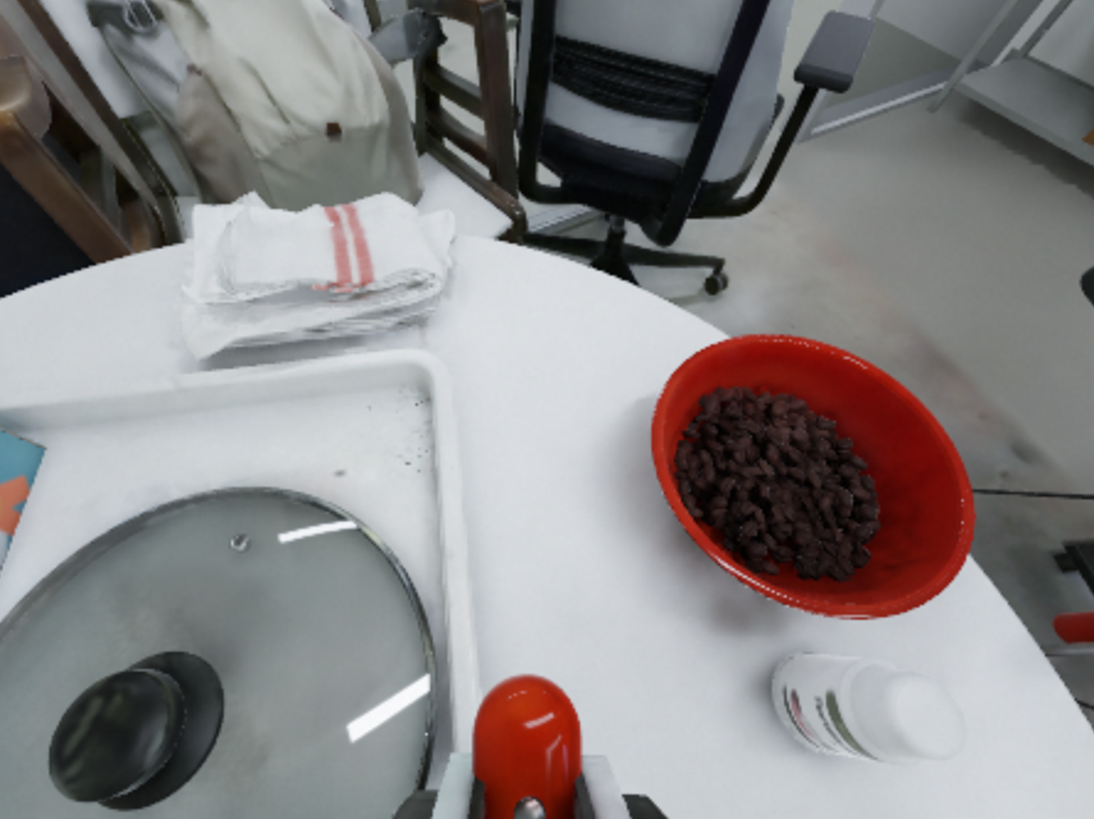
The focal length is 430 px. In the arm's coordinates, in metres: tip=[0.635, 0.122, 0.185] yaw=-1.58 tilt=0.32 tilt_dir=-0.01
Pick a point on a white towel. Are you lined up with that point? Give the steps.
White towel: at (397, 244)
Where the gripper would land: (519, 711)
Error right in the picture ≈ -0.090 m
Error up in the picture ≈ 0.299 m
Picture right, in the arm's axes = (cos(yaw), sin(yaw)) = (cos(-1.58), sin(-1.58)) = (-0.009, -1.000)
Picture up, in the arm's axes = (-sin(yaw), cos(yaw)) = (1.000, -0.009)
Move = error right * picture right + error up * picture up = -0.090 * (-0.009, -1.000) + 0.299 * (1.000, -0.009) = (0.300, 0.087) m
Target = tip + move = (0.635, 0.122) + (0.300, 0.087) = (0.935, 0.209) m
Length of the move = sqrt(0.300^2 + 0.087^2) = 0.312 m
Lined up (within 0.02 m)? 0.312 >= 0.02, so no
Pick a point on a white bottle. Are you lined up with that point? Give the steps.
White bottle: at (888, 709)
Where the gripper would land: (519, 711)
Error right in the picture ≈ 0.143 m
Error up in the picture ≈ 0.007 m
Picture right, in the arm's axes = (cos(yaw), sin(yaw)) = (cos(-1.58), sin(-1.58)) = (-0.009, -1.000)
Picture up, in the arm's axes = (-sin(yaw), cos(yaw)) = (1.000, -0.009)
Move = error right * picture right + error up * picture up = 0.143 * (-0.009, -1.000) + 0.007 * (1.000, -0.009) = (0.006, -0.143) m
Target = tip + move = (0.635, 0.122) + (0.006, -0.143) = (0.641, -0.021) m
Length of the move = sqrt(0.006^2 + (-0.143)^2) = 0.143 m
Lined up (within 0.02 m)? 0.143 >= 0.02, so no
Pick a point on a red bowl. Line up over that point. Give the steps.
Red bowl: at (925, 515)
Where the gripper would land: (519, 711)
Error right in the picture ≈ 0.217 m
Error up in the picture ≈ 0.095 m
Picture right, in the arm's axes = (cos(yaw), sin(yaw)) = (cos(-1.58), sin(-1.58)) = (-0.009, -1.000)
Picture up, in the arm's axes = (-sin(yaw), cos(yaw)) = (1.000, -0.009)
Move = error right * picture right + error up * picture up = 0.217 * (-0.009, -1.000) + 0.095 * (1.000, -0.009) = (0.093, -0.218) m
Target = tip + move = (0.635, 0.122) + (0.093, -0.218) = (0.728, -0.096) m
Length of the move = sqrt(0.093^2 + (-0.218)^2) = 0.237 m
Lined up already (within 0.02 m)? 0.237 >= 0.02, so no
